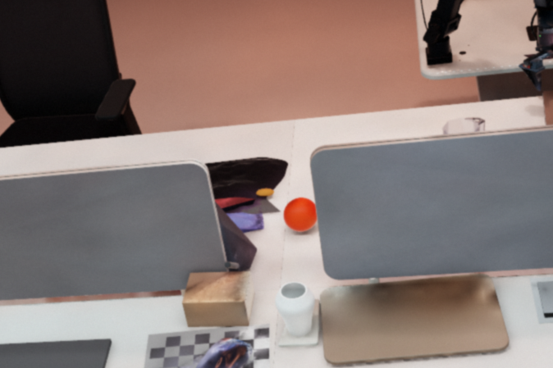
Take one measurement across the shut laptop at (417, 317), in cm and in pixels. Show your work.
Physical span ≈ 34.6 cm
Edges: (321, 326), (501, 311)
Span in the image = √((501 − 321)² + (326 − 311)²) = 181 px
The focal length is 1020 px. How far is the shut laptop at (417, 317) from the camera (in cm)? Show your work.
Distance = focal length × physical span / span in the image = 1020 × 34.6 / 181 = 195.0 cm
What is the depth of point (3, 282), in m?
2.265
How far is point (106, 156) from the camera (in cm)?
275.8
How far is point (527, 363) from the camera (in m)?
1.869
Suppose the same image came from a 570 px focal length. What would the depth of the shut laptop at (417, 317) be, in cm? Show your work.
Distance = focal length × physical span / span in the image = 570 × 34.6 / 181 = 109.0 cm
